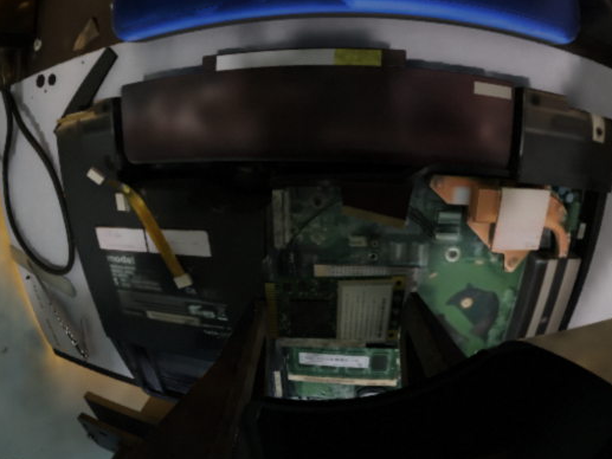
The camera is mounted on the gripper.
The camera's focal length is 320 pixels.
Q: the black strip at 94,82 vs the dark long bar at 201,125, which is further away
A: the black strip
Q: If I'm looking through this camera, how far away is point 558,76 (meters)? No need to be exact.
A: 0.13 m
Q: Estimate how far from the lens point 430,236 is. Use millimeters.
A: 149 mm
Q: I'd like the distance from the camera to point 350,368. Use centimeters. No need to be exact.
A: 18 cm
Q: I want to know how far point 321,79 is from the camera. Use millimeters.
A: 126 mm
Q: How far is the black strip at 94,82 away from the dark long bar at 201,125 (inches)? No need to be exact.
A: 4 in
